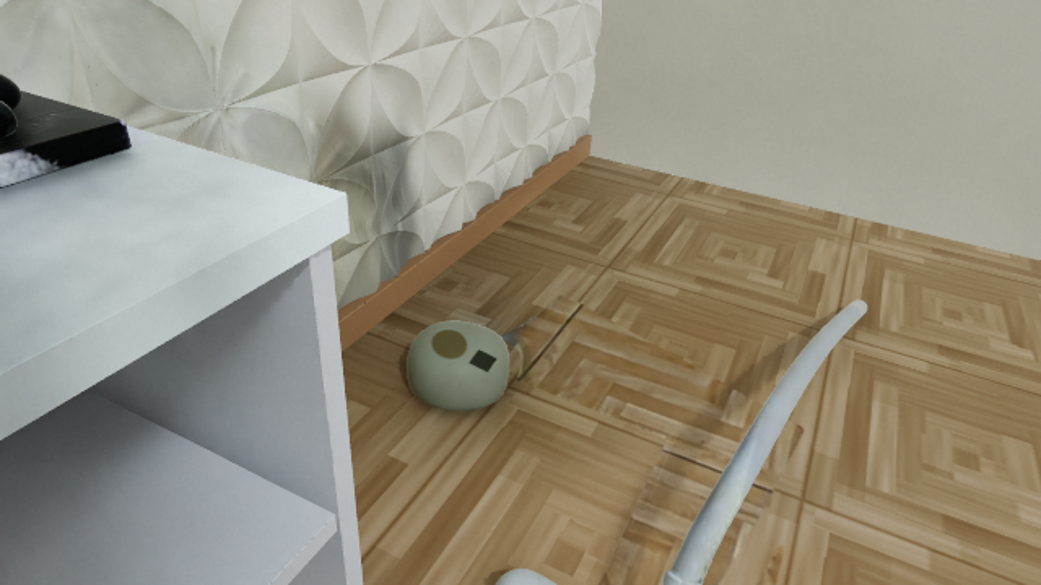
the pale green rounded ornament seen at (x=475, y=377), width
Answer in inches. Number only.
6.1

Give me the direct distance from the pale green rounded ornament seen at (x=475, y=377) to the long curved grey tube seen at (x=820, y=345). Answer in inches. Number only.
20.2

